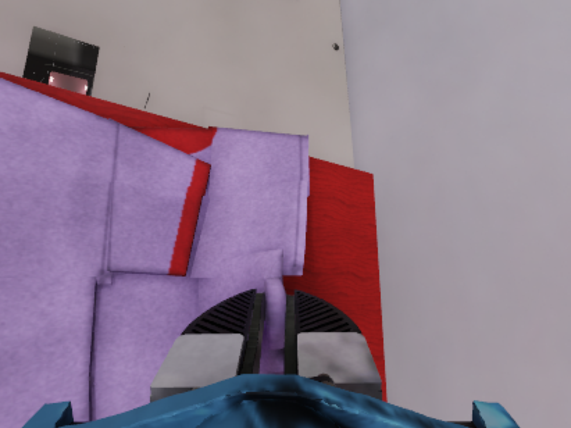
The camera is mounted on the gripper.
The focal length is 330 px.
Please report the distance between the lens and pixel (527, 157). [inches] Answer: 12.7 inches
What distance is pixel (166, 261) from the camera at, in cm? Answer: 25.3 centimetres
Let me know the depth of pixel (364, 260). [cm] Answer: 36.8 centimetres
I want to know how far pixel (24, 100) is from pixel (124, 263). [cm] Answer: 13.1 centimetres
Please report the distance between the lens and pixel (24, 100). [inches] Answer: 9.0 inches
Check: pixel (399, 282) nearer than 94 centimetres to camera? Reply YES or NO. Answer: YES
